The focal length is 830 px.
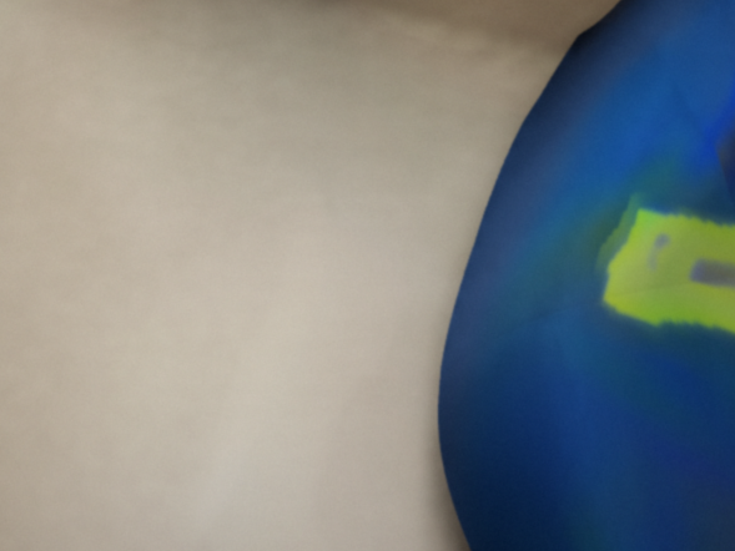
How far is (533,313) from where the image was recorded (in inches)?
12.23

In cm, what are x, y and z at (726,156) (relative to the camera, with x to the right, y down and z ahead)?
(13.6, -4.5, 31.6)

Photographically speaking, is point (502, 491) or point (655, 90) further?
point (655, 90)

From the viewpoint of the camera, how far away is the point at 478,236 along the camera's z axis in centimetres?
39.0

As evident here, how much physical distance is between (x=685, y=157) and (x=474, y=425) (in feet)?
0.428

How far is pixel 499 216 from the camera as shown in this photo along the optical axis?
1.255 ft

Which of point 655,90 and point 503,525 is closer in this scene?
point 503,525

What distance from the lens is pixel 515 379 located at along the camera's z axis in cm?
30.3

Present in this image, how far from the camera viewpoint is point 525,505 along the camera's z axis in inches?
11.32

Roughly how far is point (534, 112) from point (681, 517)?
217 mm

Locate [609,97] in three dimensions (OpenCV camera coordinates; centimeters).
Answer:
(10.6, -7.8, 36.4)

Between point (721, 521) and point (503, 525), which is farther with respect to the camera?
point (503, 525)

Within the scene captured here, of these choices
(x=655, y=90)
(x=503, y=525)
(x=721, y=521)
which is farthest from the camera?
(x=655, y=90)

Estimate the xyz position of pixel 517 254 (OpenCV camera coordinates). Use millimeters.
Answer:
(62, -8, 341)

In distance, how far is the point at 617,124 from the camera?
34.4 cm

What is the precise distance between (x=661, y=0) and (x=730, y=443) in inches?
7.96

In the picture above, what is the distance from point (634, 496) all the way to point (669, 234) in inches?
3.80

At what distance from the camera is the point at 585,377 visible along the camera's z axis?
28.9 centimetres

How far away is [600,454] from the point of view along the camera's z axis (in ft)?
0.911

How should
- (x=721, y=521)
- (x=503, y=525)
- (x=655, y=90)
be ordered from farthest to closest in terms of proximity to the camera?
1. (x=655, y=90)
2. (x=503, y=525)
3. (x=721, y=521)

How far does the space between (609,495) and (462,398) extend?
7.3cm

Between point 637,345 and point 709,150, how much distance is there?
8.5 centimetres

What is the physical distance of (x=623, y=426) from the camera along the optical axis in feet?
0.922
